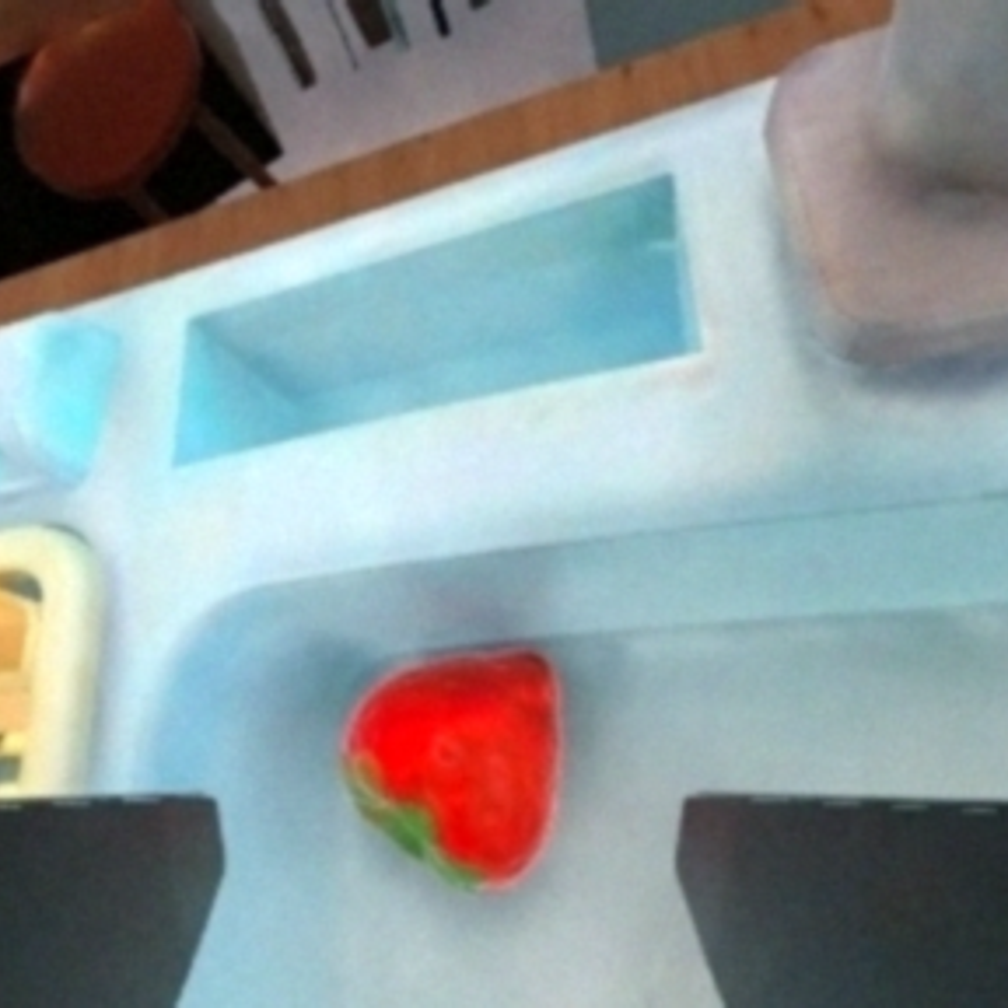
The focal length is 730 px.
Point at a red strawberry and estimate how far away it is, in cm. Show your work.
Position in the image: (421, 733)
Edge pixels: (449, 655), (449, 885)
Size in pixels = 885 − 655 = 230 px
Real size ≈ 3.9 cm
Depth = focal length × real size / size in pixels = 730 × 3.9 / 230 = 12.4 cm
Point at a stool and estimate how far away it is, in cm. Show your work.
Position in the image: (92, 96)
Edge pixels: (33, 171), (198, 98)
Size in pixels = √((198 − 33)² + (171 − 98)²) = 180 px
Real size ≈ 22.2 cm
Depth = focal length × real size / size in pixels = 730 × 22.2 / 180 = 90.0 cm
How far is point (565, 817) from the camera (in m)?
0.15
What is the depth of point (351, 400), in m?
0.17
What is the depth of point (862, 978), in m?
0.05
